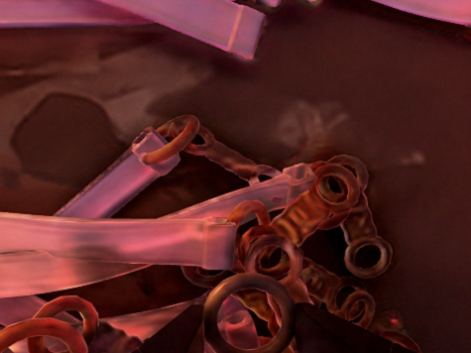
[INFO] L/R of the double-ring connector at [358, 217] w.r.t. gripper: right
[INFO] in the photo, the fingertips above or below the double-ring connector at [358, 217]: below
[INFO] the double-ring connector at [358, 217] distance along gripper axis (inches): 1.9
